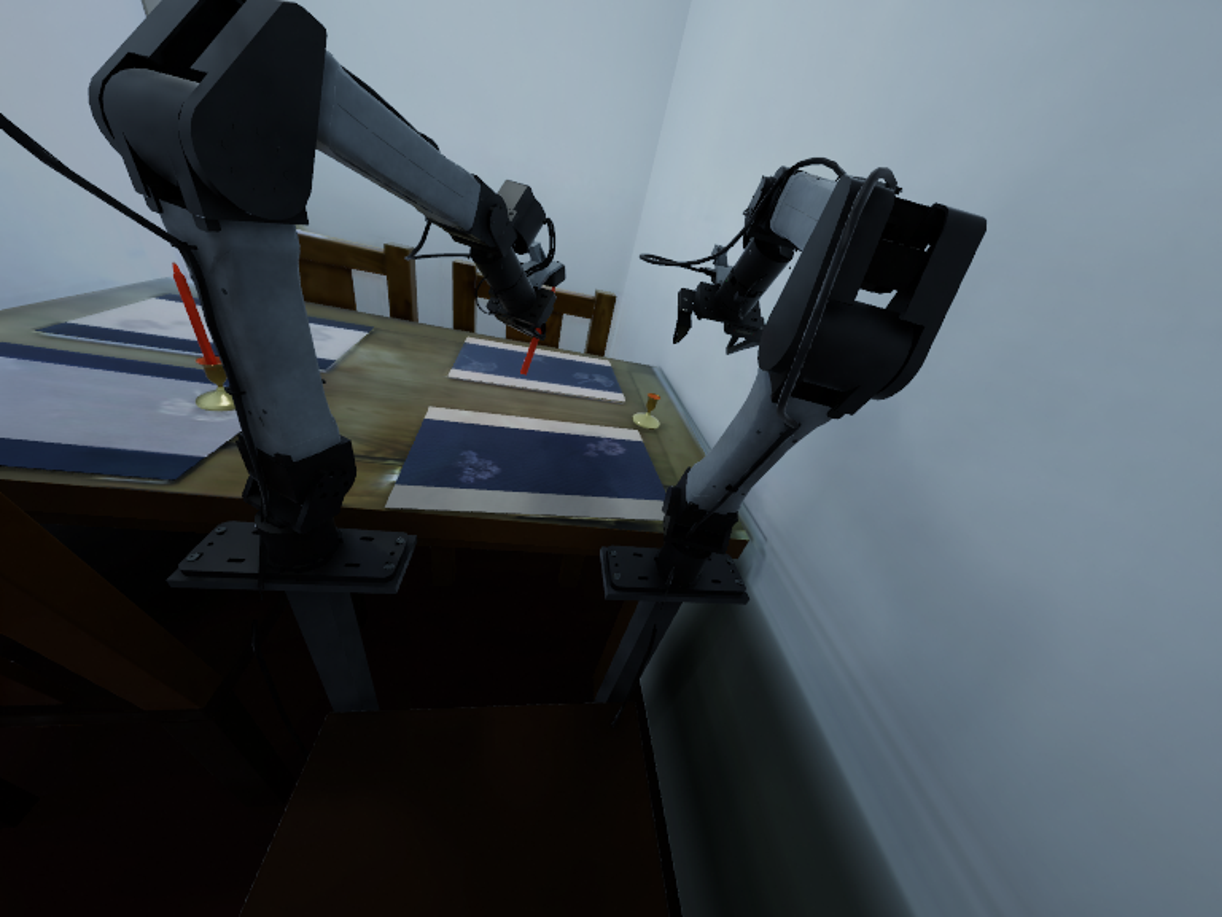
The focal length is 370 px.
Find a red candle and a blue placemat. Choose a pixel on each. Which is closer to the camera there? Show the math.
Red candle: at (207, 351), depth ≈ 57.0 cm
Blue placemat: at (513, 448), depth ≈ 70.1 cm
Depths: 57.0 < 70.1
Closer to the camera: red candle
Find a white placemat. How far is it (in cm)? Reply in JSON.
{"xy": [155, 317], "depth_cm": 78.9}
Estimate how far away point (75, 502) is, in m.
0.456
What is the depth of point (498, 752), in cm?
56.5
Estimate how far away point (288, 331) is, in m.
0.301
